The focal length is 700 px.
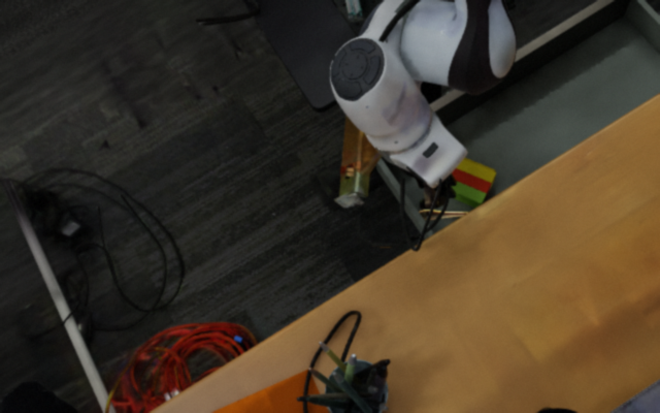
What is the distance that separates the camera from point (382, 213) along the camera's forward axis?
1.976 metres

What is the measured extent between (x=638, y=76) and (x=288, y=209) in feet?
3.582

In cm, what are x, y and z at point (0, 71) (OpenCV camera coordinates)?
(-109.5, -44.7, 231.8)

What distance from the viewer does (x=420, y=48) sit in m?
0.796

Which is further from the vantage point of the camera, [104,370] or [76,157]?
[76,157]

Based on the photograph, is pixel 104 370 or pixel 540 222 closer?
pixel 540 222

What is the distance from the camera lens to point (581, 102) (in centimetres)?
116.0

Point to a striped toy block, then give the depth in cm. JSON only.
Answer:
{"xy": [475, 184], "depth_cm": 110.8}

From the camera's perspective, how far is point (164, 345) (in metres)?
1.891

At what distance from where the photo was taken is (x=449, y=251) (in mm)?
955

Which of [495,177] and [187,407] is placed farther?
[495,177]

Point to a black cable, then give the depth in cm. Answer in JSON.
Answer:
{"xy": [349, 341], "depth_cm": 87.3}

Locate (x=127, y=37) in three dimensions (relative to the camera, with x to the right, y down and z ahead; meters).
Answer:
(-0.665, -0.553, 2.289)

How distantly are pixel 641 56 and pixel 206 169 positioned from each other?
129.5 centimetres

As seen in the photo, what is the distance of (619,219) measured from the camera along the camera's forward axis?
936 mm

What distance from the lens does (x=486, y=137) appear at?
116.4cm

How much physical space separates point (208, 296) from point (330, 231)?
0.390 meters

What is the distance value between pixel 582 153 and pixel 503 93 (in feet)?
0.820

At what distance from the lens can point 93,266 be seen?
80.72 inches
